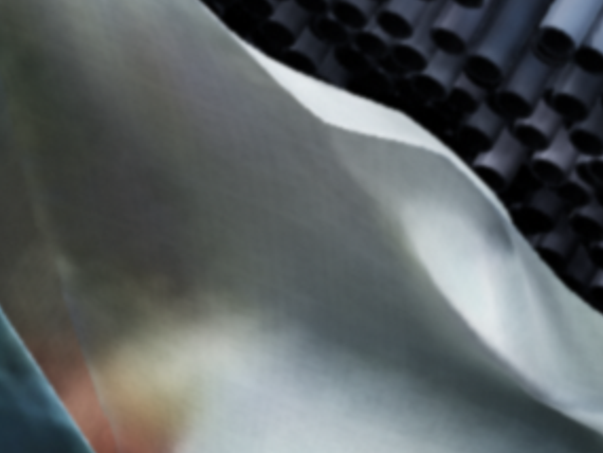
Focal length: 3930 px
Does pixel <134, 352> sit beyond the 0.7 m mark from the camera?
yes
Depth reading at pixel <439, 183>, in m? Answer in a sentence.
Pixel <439, 183> is at a depth of 1.42 m.
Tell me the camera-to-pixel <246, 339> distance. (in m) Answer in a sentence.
The z-distance from the camera to pixel <246, 339> is 1.61 m.
